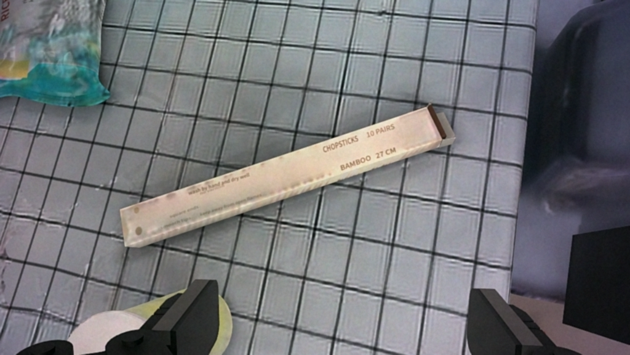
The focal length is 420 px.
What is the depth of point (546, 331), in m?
0.96
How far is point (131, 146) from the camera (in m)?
0.47
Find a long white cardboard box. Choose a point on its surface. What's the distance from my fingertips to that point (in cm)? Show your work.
Where the fingertips would meet: at (341, 302), depth ≈ 15.1 cm
Long white cardboard box: at (307, 165), depth ≈ 40.4 cm
Forward = object depth - fingertip depth = 40.4 - 15.1 = 25.3 cm
Right of the fingertips ≈ -1.7 cm
Down from the fingertips ≈ -5.6 cm
Straight-line distance = √(forward² + right² + down²) = √(25.3² + (-1.7)² + (-5.6)²) = 26.0 cm
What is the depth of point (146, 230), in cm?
41.7
